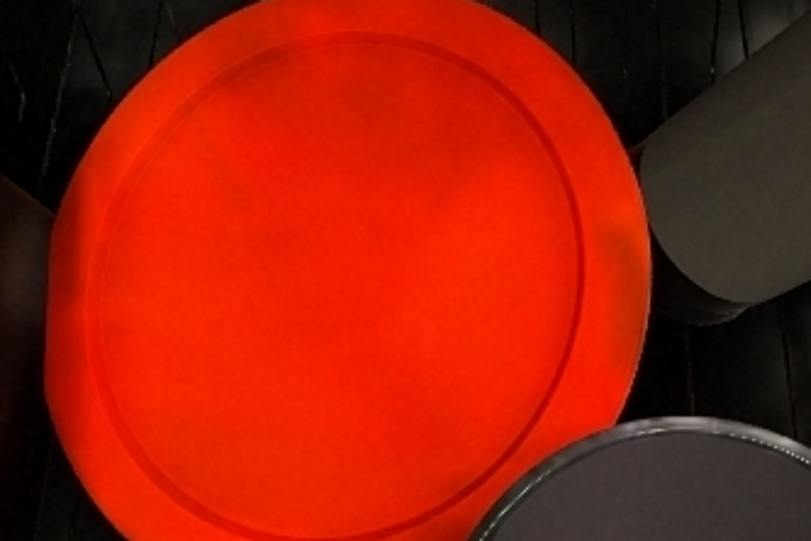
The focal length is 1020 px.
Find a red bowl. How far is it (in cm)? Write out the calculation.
Location: (427, 339)
Opposite edges: (102, 511), (571, 68)
Apparent size = sqrt((571 - 102)**2 + (511 - 68)**2) = 645 px
Actual size ~ 15.6 cm
Depth = focal length * actual size / apparent size = 1020 * 15.6 / 645 = 24.7 cm
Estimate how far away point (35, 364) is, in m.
0.26
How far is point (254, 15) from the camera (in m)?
0.27
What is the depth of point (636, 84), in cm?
34.4
